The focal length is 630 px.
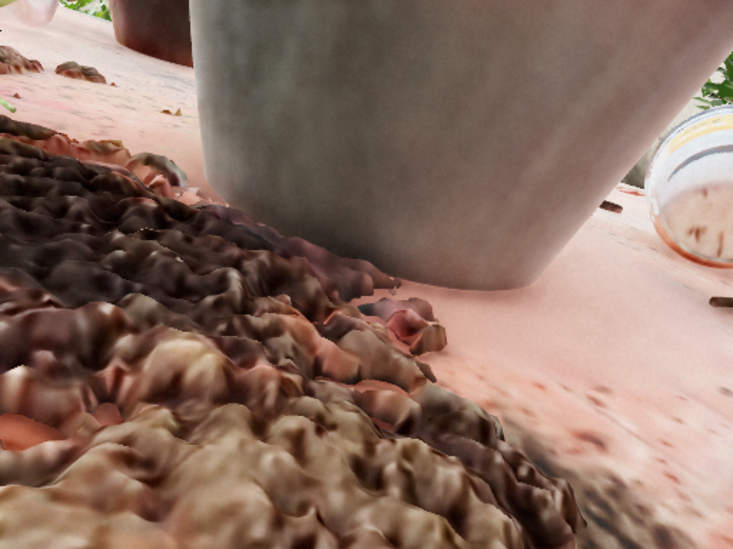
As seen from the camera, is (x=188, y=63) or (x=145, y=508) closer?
(x=145, y=508)

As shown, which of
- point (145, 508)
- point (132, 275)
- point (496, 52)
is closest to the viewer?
point (145, 508)

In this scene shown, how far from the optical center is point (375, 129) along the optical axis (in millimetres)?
180

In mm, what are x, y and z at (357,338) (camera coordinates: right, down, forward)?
(-2, 15, 149)

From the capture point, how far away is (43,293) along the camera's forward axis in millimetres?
119

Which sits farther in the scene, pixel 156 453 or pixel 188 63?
pixel 188 63

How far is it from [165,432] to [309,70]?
0.116 meters

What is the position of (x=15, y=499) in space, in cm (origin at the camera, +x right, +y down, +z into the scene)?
(-4.3, 2.8, 7.7)

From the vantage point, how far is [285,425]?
0.343ft

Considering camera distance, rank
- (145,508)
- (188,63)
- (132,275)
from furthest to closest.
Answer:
1. (188,63)
2. (132,275)
3. (145,508)

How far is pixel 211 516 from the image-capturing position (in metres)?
0.084

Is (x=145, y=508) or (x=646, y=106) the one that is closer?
(x=145, y=508)

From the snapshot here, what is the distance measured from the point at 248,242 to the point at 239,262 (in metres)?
0.016

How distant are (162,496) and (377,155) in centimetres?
12.2

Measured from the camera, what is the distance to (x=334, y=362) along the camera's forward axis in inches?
5.62

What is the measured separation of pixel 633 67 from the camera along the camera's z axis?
0.176 meters

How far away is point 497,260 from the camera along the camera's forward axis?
214 mm

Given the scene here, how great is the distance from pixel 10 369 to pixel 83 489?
3.4 centimetres

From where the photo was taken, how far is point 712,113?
1.332 feet

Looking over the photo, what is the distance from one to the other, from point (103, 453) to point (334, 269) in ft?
0.352

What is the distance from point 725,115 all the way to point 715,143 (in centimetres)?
4.6

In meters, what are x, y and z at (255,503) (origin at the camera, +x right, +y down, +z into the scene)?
(-0.015, 0.031, 0.085)

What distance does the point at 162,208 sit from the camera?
179 millimetres
